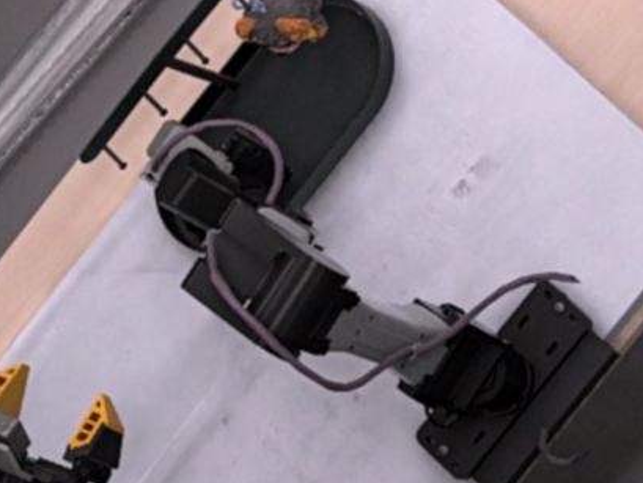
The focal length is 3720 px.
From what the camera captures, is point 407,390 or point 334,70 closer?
point 407,390

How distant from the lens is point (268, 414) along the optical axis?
3641 mm

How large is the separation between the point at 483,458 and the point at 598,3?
45.1 cm

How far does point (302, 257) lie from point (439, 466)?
0.45 metres

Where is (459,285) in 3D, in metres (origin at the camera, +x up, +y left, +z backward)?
(-0.042, -0.133, -3.566)

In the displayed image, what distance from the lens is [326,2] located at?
368.2cm

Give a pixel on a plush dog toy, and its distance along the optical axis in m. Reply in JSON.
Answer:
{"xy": [293, 13], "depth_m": 3.552}

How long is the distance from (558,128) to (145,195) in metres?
0.46

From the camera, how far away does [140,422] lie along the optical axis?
370.6cm

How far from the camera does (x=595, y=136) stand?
11.567 feet

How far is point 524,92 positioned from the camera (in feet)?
11.71

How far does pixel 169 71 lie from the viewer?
148.91 inches

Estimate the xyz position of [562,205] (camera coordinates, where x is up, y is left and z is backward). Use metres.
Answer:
(0.034, -0.228, -3.530)

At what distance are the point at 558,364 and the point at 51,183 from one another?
1227 millimetres

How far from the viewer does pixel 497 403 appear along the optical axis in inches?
136.34

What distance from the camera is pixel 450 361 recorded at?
11.108 ft

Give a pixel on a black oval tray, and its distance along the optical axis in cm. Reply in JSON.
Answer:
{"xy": [299, 96], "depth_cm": 367.8}

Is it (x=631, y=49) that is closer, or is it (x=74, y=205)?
(x=631, y=49)
